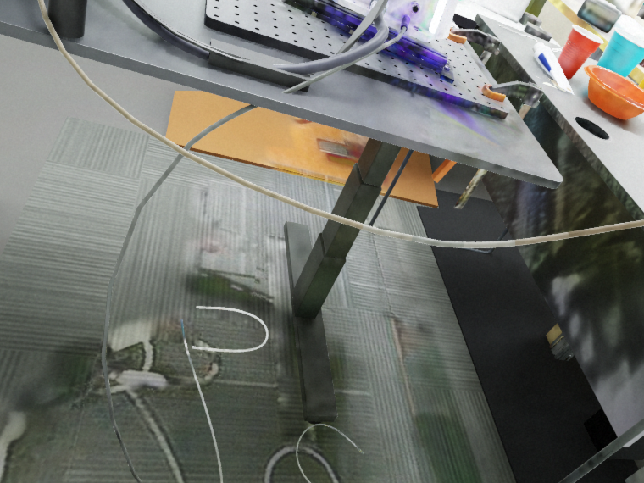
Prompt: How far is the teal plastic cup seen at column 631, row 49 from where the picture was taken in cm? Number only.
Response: 114.6

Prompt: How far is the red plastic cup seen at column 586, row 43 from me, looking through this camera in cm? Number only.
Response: 110.9

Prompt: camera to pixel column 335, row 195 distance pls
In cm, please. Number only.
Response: 185.8

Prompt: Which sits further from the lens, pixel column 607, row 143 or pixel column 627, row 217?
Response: pixel column 607, row 143

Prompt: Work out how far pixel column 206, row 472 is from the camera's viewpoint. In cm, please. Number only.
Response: 103.7

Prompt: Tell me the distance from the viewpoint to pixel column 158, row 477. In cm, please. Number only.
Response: 100.4

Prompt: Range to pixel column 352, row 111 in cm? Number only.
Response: 63.7

